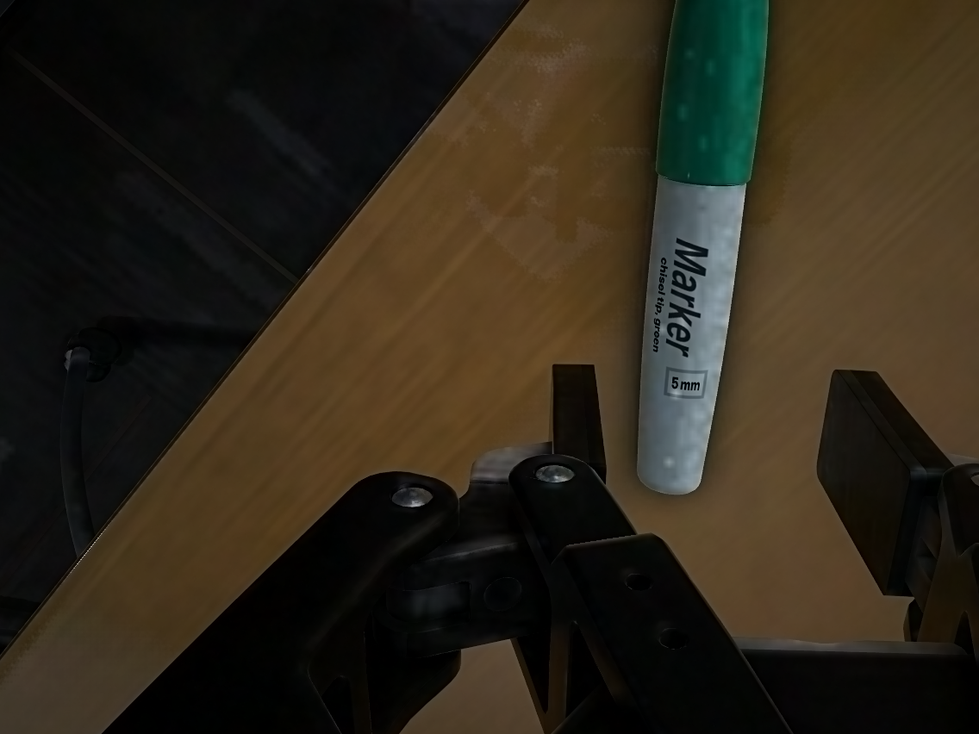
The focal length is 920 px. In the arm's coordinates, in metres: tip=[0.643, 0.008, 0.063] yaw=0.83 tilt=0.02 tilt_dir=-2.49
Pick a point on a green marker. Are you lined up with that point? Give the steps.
Green marker: at (708, 216)
Going straight down, the gripper lands at: (670, 306)
Offset right in the image ≈ 0.006 m
Offset up in the image ≈ 0.023 m
Image right, in the arm's axes = (cos(yaw), sin(yaw)) = (cos(0.83), sin(0.83)) = (0.675, 0.738)
Image up, in the arm's axes = (-sin(yaw), cos(yaw)) = (-0.738, 0.675)
Move = offset right · image right + offset up · image up = 0.006 · (0.675, 0.738) + 0.023 · (-0.738, 0.675) = (-0.013, 0.020) m
Target = tip + move = (0.643, 0.008) + (-0.013, 0.020) = (0.630, 0.028) m
Length of the move = √((-0.013)² + 0.020²) = 0.024 m
Lined up (within 0.02 m)? 0.024 ≥ 0.02, so no
